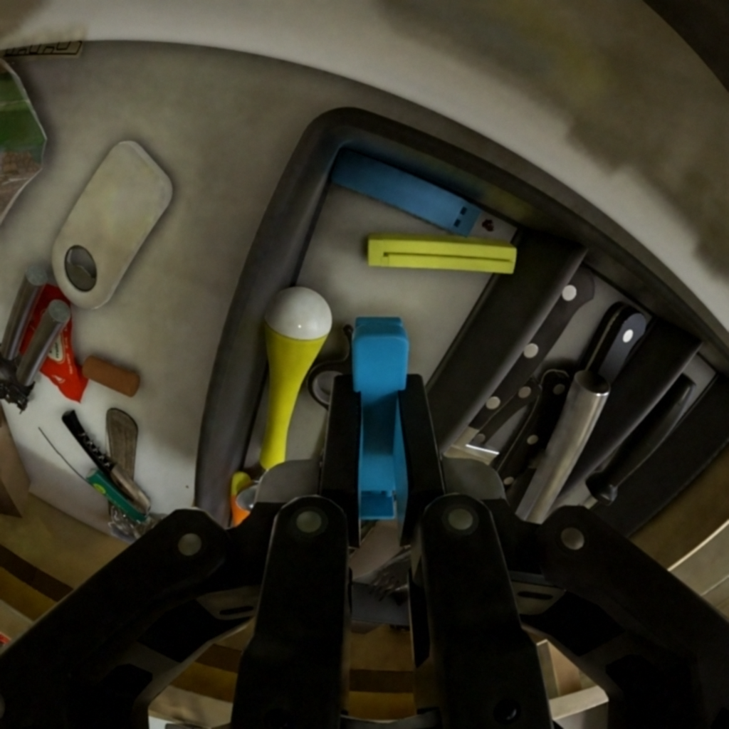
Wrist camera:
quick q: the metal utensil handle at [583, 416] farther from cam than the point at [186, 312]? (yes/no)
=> no
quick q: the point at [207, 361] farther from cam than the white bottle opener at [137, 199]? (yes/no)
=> yes
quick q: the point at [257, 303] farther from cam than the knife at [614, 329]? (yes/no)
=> no
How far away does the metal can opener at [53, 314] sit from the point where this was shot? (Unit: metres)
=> 0.161 metres
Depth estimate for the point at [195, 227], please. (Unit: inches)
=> 6.3 inches
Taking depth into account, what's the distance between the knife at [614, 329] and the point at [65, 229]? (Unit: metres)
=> 0.304 metres
